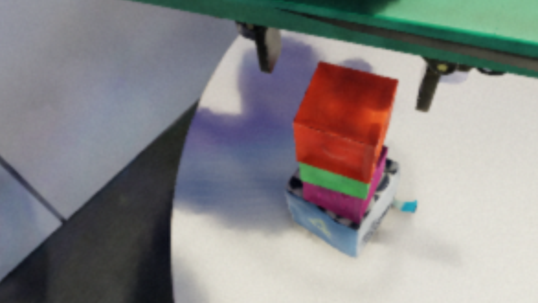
the depth at the red-orange block seen at (338,140)? (in centimetres) No need to be exact. Write numbers in words.
Thirty-two centimetres

Is the breadth of the red-orange block seen at (338,140) smaller than 3.5 centimetres?
No

